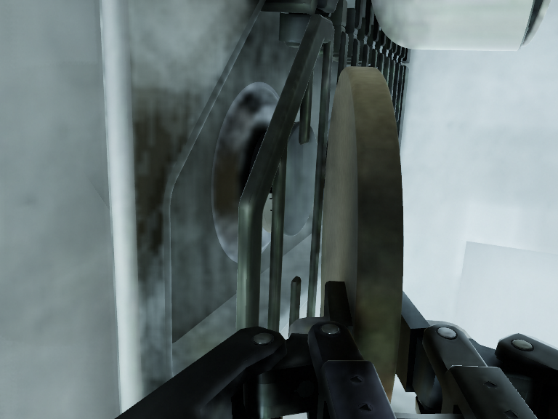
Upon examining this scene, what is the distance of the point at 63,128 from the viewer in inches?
6.19

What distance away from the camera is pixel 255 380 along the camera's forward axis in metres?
0.12

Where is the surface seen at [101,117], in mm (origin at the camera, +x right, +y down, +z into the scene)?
(-68, -35, 173)

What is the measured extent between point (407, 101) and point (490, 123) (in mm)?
118

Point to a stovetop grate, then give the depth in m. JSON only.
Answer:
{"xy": [298, 90], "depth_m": 0.234}

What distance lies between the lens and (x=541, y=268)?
66.3 cm

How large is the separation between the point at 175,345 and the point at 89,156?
149 mm

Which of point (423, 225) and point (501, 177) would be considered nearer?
point (501, 177)

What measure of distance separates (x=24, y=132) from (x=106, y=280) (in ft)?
0.23

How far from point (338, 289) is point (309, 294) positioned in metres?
0.16

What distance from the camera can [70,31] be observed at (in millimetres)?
154

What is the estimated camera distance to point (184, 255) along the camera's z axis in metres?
0.27

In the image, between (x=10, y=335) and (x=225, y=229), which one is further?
(x=225, y=229)

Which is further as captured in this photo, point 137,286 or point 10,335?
point 137,286

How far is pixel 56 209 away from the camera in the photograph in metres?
0.16

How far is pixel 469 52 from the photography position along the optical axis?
24.33 inches

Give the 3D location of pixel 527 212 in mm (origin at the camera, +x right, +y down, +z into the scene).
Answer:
(351, 5, 631)

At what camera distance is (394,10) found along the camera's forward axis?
0.32 meters
